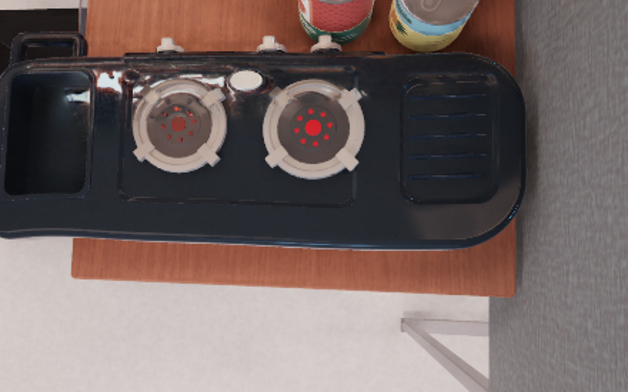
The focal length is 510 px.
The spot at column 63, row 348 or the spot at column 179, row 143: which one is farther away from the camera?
the spot at column 63, row 348
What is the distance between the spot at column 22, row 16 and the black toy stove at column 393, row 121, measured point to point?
about 0.998 m
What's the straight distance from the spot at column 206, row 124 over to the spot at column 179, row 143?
about 0.027 m
